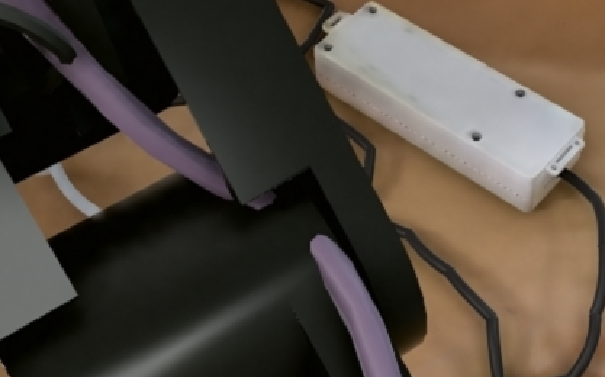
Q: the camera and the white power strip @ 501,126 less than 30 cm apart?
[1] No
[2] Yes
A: [1]
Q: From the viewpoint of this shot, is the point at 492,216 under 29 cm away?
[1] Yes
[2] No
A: [2]
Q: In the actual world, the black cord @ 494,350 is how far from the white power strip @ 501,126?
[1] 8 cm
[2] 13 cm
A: [2]
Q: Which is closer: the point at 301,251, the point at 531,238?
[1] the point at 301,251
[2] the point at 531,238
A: [1]
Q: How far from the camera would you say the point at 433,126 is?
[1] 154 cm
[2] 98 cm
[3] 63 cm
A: [3]
